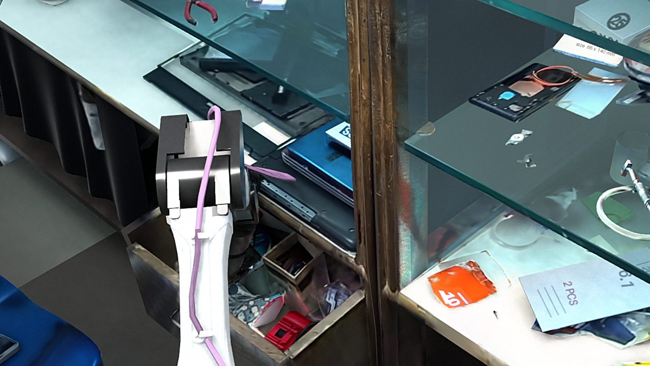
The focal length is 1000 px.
Given 2.8 m, is the orange packet at (446, 282) nearer the camera than that? (Y/N) Answer: Y
Camera distance of the opened phone at (523, 88), in metres? No need to be exact. Answer: ~1.2 m
What's the camera's distance to the surface at (280, 274), in metres? No need to be exact. Answer: ~1.5 m
is the camera less than 0.57 m away from the surface at (273, 353)
(Y/N) Answer: N
Is the surface at (24, 327) less than 1 m from the camera? (Y/N) Answer: N
How far is the surface at (551, 307) from me, looking through this camera, in metres? No need to be exact. Answer: ~1.2 m
How far back from the lens is the surface at (284, 133), in metres? No need to be exact. Answer: ~1.6 m
Depth to the surface at (53, 241), please. Answer in metres. No need to be exact. Answer: ~2.4 m
